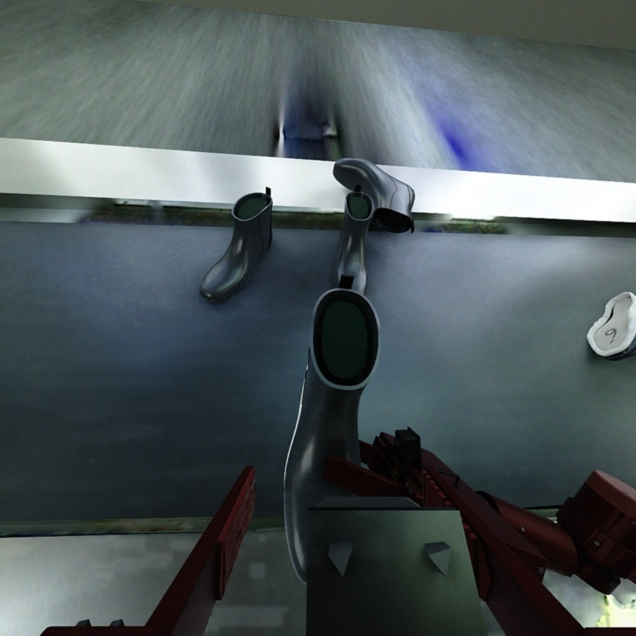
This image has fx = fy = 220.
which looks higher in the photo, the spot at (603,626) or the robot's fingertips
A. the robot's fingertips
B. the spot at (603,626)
A. the robot's fingertips
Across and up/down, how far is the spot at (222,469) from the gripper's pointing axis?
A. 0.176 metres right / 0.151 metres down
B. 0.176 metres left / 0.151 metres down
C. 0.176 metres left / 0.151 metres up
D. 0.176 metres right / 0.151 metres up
B. 0.176 metres left / 0.151 metres down
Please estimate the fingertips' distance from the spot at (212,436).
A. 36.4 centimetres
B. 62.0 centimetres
A. 36.4 centimetres
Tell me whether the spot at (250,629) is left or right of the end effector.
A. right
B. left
B. left
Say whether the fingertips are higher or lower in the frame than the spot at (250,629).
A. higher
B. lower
A. higher
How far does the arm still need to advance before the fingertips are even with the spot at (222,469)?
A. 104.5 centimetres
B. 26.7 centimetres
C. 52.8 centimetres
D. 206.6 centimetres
B. 26.7 centimetres
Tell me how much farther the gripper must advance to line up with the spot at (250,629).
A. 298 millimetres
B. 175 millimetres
B. 175 millimetres
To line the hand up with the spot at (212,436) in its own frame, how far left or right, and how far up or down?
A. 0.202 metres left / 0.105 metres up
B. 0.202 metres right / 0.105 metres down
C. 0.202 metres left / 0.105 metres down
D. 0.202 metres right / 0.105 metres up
C. 0.202 metres left / 0.105 metres down
